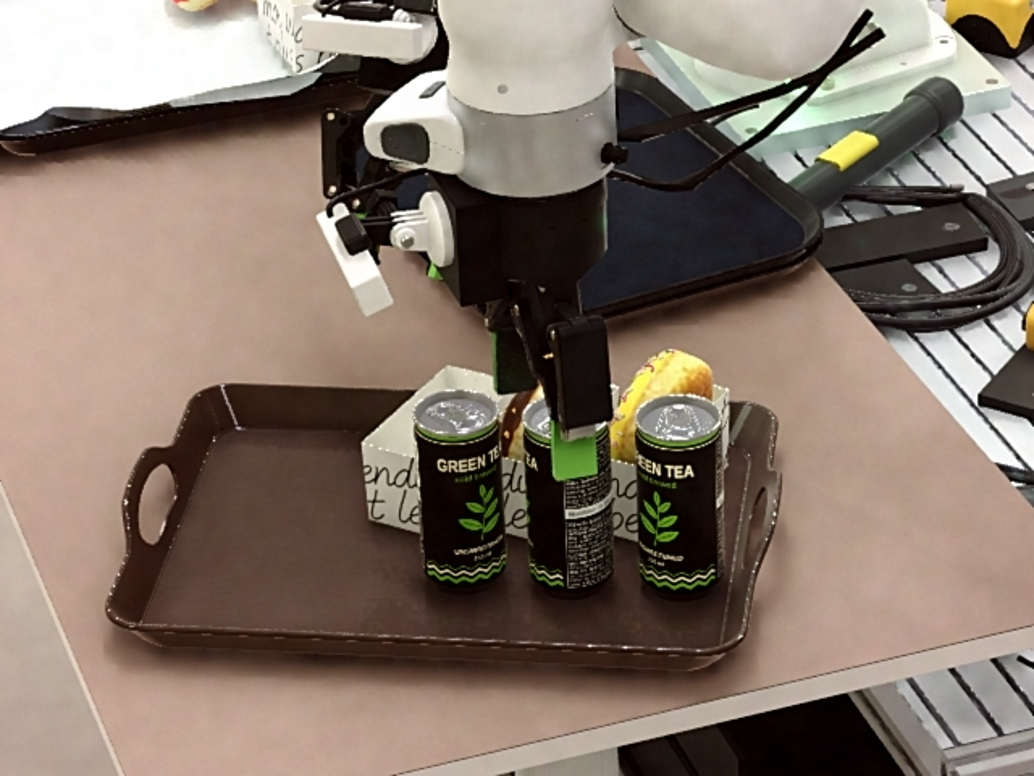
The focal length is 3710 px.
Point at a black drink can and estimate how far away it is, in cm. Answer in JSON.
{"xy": [672, 493], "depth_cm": 221.6}
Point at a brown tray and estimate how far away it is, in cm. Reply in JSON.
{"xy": [235, 455], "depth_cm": 243.0}
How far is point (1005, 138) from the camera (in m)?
3.106
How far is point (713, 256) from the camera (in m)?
2.616
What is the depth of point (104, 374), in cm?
253.6
